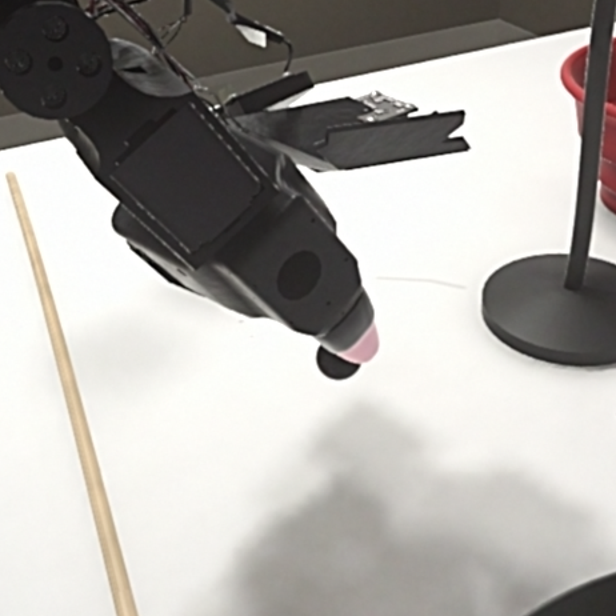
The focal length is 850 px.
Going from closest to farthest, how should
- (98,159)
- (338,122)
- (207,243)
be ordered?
(98,159), (207,243), (338,122)

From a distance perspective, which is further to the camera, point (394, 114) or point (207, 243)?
point (394, 114)

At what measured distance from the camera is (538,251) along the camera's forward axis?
1.504ft

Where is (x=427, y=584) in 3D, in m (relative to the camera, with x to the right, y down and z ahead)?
(0.041, 0.094, 0.290)

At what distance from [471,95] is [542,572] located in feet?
1.448

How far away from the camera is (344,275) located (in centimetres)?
24.1

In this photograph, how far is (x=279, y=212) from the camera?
220 millimetres

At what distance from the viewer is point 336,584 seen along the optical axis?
0.293 meters

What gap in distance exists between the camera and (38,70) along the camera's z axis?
0.561 ft

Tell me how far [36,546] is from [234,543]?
0.239ft

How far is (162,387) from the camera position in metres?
0.385

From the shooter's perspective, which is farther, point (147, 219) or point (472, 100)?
point (472, 100)

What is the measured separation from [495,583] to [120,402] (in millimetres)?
180

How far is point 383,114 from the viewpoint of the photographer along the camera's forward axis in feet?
0.882

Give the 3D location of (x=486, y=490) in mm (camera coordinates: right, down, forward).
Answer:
(68, 69, 322)

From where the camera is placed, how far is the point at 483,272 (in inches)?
17.50

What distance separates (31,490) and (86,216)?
22.7cm
